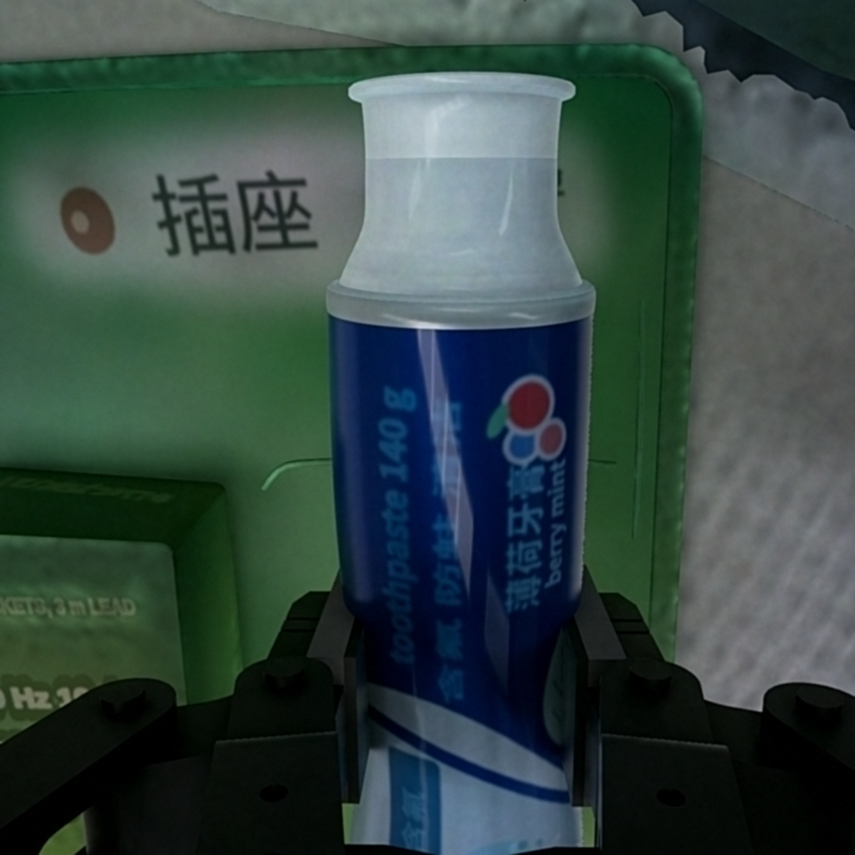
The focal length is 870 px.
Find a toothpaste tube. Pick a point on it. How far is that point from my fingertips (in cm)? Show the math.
Where the fingertips would meet: pixel (462, 632), depth ≈ 14.7 cm
Toothpaste tube: pixel (459, 226), depth ≈ 10.8 cm
Ahead = object depth - fingertip depth = 10.8 - 14.7 = -3.9 cm
Right of the fingertips ≈ -0.2 cm
Down from the fingertips ≈ -5.9 cm
Distance = √(ahead² + right² + down²) = √((-3.9)² + (-0.2)² + (-5.9)²) = 7.1 cm
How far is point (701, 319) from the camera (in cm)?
21.2
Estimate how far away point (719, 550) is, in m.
0.225
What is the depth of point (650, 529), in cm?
22.1
